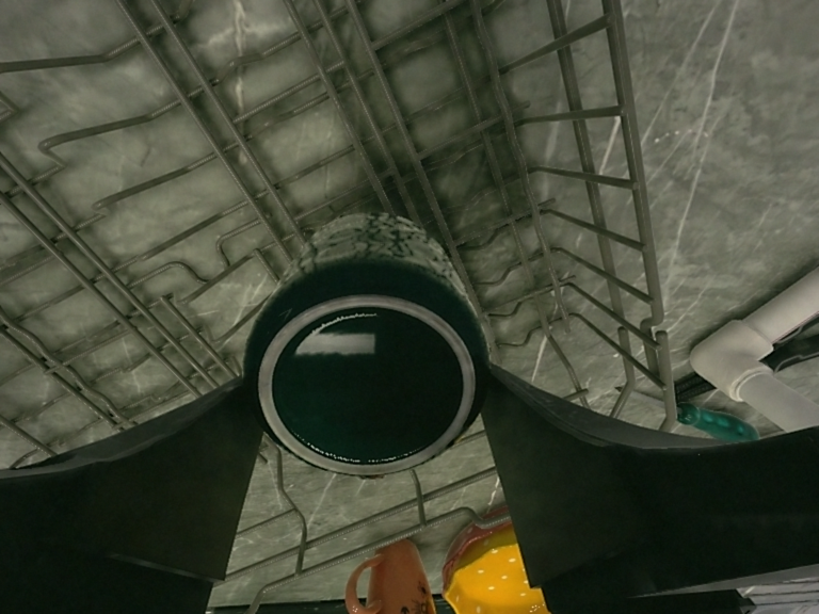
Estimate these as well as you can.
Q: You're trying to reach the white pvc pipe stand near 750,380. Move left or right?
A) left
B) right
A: B) right
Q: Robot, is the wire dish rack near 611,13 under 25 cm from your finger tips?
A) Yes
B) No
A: A) Yes
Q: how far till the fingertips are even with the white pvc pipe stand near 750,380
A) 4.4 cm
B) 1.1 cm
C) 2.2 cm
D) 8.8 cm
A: A) 4.4 cm
